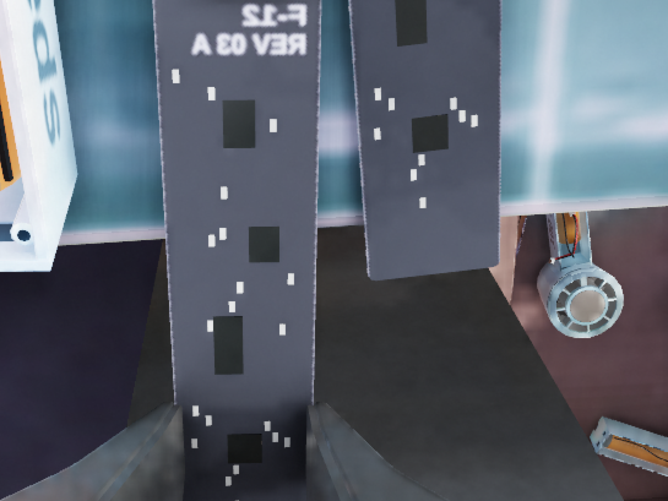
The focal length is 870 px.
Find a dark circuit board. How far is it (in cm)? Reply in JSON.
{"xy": [414, 195], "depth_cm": 12.5}
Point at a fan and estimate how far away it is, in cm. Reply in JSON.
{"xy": [576, 298], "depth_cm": 67.9}
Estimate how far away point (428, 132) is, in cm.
12.0
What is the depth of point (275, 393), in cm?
12.3
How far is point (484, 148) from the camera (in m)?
0.12
